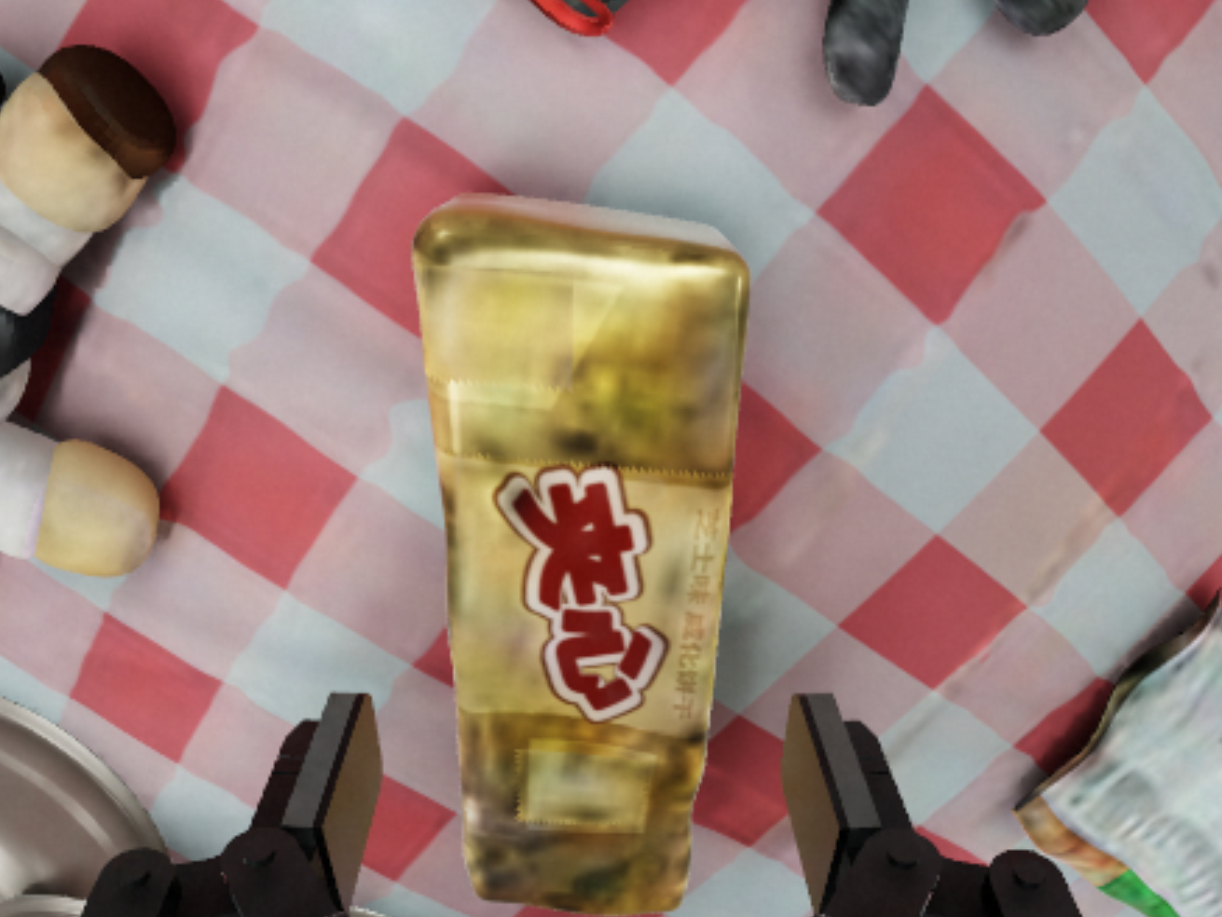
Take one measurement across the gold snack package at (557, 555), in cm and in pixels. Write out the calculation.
Physical size ≈ 5.4 cm
Opposite edges: (447, 545), (724, 571)
Size in pixels = √((724 - 447)² + (571 - 545)²) = 278 px
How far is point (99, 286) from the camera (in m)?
0.192
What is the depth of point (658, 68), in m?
0.172
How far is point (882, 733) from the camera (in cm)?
25.5
